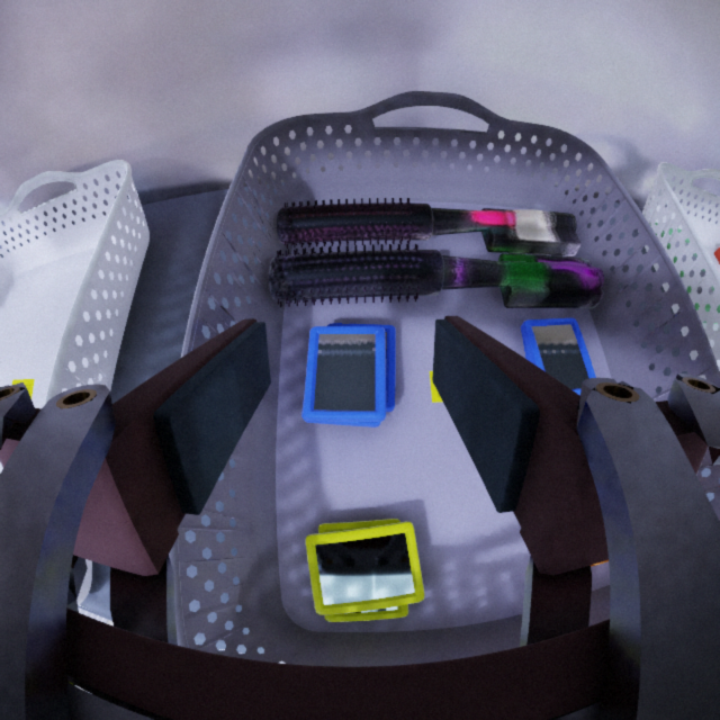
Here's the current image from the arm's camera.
What's the straight distance from the small blue framed mirror at pixel (332, 369) over to the surface at (365, 428)?
About 3.7 cm.
Say how far the hair brush at pixel (365, 224) is from the small yellow framed mirror at pixel (383, 556).
About 20.2 cm.
the depth at the hair brush at pixel (365, 224)?
About 23.2 cm.
Depth to the surface at (422, 524), please.
About 17.0 cm.
Which one is more distant from the lens: the small yellow framed mirror at pixel (383, 556) or the small blue framed mirror at pixel (332, 369)?
The small blue framed mirror.
